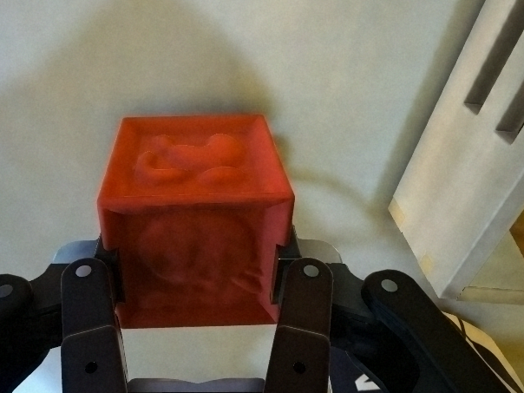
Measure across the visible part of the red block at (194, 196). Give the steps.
True span ≈ 7.3 cm
Opposite edges: (193, 116), (198, 326)
Apparent span = √((198 - 193)² + (326 - 116)²) = 210 px
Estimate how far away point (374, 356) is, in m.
0.111
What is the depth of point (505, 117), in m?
0.136
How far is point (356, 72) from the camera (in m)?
0.165
